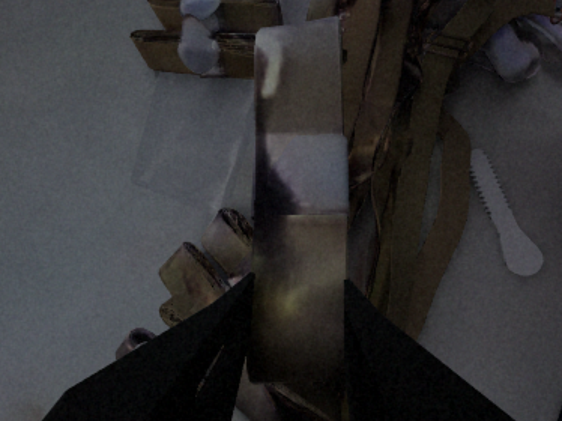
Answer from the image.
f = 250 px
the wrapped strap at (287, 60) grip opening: 5cm
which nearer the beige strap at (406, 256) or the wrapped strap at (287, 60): the wrapped strap
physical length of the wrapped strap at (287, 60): 18cm
